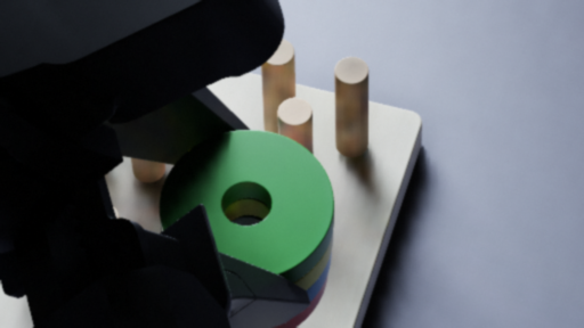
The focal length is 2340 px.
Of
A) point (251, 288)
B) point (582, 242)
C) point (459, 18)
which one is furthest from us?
point (459, 18)

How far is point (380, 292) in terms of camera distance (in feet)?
2.180

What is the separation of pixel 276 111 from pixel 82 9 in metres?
0.183

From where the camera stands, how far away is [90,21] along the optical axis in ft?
1.595

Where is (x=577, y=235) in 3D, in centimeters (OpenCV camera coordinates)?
(8.2, 2.1, 67.3)

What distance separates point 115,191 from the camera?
67.1 centimetres

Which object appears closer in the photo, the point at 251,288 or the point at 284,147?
the point at 251,288

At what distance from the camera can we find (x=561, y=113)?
69.6 centimetres

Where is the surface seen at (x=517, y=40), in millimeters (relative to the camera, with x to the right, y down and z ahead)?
(69, -38, 711)

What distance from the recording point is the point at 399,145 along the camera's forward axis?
0.676 m

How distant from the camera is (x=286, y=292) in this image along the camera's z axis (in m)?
0.580

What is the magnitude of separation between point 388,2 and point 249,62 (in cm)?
22.5

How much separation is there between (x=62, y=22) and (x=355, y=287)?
7.35 inches

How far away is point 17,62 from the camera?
1.603 ft

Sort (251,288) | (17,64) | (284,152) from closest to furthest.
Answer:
(17,64)
(251,288)
(284,152)

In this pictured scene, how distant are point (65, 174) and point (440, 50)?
0.739 feet

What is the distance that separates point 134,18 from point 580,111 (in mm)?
245

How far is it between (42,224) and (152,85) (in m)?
0.047

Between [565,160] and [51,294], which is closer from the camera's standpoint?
[51,294]

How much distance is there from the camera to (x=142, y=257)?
1.672 ft

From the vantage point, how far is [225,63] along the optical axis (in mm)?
498

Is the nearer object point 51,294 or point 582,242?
point 51,294

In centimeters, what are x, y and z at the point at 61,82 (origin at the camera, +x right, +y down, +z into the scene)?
(-4.8, -1.7, 48.9)
